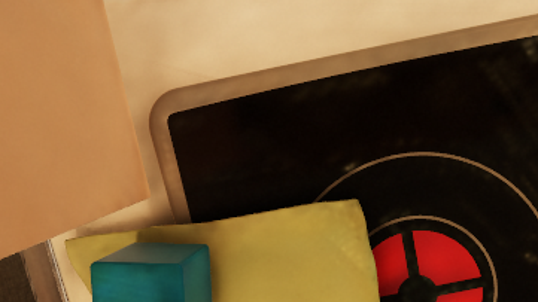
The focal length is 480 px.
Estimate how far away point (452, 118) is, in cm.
17.1
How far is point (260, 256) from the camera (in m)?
0.172
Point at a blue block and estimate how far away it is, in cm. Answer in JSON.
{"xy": [167, 289], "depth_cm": 14.2}
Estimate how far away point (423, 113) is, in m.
0.170
